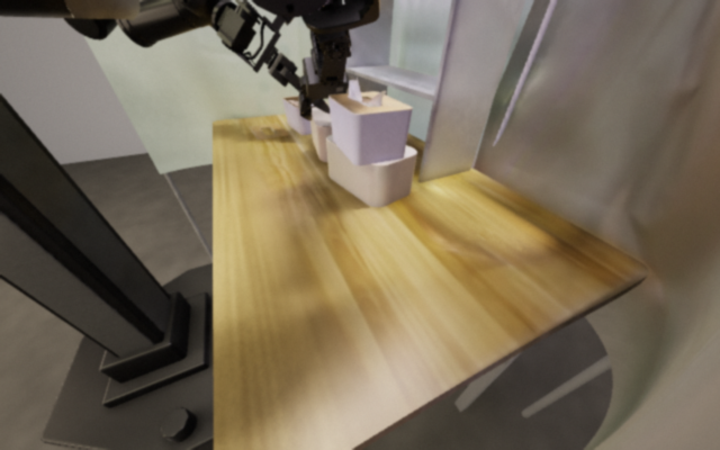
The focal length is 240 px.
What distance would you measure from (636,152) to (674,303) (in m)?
0.213

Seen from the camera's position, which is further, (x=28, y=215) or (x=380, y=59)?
(x=380, y=59)

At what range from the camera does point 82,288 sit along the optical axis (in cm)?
44.0

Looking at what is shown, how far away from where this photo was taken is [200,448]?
1.772 ft

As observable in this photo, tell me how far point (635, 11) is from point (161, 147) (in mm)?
1218

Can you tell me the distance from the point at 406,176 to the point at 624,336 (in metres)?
0.445

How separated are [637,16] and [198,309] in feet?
3.712

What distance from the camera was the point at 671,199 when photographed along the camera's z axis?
31.1cm

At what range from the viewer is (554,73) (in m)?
0.445

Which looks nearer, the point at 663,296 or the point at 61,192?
the point at 663,296

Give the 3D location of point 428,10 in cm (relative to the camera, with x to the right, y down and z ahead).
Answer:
(17.1, -53.9, 60.7)

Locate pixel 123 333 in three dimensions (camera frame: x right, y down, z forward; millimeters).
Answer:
(-522, 239, 532)

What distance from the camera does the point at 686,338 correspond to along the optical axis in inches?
11.10

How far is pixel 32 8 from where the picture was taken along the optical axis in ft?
0.799

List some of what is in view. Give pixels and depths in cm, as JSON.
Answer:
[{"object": "cream tissue box", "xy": [389, 177], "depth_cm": 42.5}, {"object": "white tissue", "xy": [352, 86], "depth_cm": 40.7}]

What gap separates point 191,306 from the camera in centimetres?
76.2

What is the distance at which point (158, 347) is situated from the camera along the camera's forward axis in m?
0.589

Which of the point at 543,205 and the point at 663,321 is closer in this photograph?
the point at 663,321
